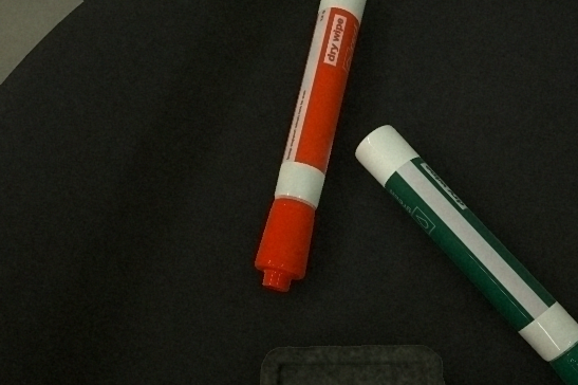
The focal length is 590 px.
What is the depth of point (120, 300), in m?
0.203
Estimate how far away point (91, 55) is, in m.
0.249
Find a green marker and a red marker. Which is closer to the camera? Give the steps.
Green marker: pixel (497, 279), depth ≈ 18.3 cm
Red marker: pixel (338, 19), depth ≈ 21.8 cm
Comparison: 18.3 < 21.8
Answer: green marker
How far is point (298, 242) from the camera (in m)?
0.191
